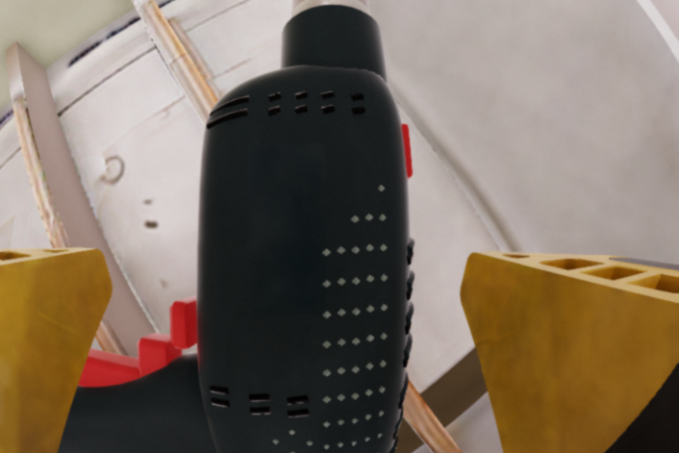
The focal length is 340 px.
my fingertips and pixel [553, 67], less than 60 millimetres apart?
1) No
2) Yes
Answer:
1
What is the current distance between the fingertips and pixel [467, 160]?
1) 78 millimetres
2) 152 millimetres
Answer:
2
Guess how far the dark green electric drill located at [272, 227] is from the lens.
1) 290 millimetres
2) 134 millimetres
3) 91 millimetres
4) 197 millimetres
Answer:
3
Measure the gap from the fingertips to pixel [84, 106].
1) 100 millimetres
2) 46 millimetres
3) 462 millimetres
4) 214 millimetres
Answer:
4
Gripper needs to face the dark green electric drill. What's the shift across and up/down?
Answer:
2 millimetres left, then 6 millimetres up
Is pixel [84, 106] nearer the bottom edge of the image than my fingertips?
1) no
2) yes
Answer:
1
